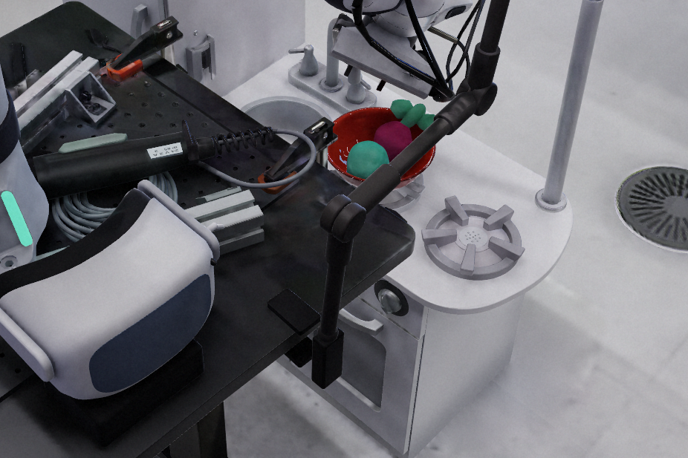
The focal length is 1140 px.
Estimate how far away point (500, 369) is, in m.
1.93
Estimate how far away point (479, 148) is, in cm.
170.9
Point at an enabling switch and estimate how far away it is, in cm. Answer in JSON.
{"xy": [121, 153], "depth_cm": 119.1}
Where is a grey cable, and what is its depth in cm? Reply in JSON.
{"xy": [275, 130], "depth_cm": 122.5}
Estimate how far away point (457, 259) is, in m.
1.54
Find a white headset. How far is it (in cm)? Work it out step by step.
Position in the image: (140, 283)
Opposite edges: (21, 357), (213, 234)
Size in the image = √((213 - 21)² + (357 - 234)²) = 228 px
Actual size ≈ 19.8 cm
Distance = focal length × actual size / size in the image = 1140 × 19.8 / 228 = 99.0 cm
